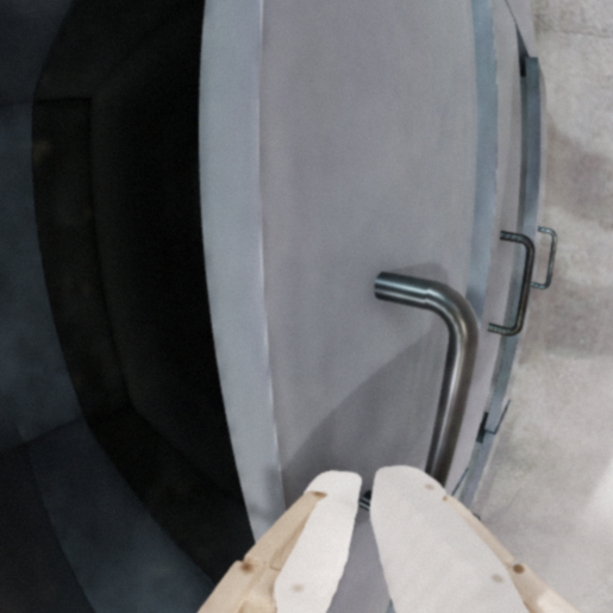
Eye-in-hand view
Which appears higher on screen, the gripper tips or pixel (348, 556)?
the gripper tips
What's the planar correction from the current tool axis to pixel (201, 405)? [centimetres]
14 centimetres left, 11 centimetres down
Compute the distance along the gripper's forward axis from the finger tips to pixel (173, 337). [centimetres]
approx. 22 centimetres
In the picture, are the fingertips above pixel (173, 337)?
no
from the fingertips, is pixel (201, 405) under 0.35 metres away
yes
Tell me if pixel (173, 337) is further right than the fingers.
no
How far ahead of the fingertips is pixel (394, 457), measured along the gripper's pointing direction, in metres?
approx. 0.04 metres
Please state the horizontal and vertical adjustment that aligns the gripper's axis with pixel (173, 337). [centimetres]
16 centimetres left, 4 centimetres down
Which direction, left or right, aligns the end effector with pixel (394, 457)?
right
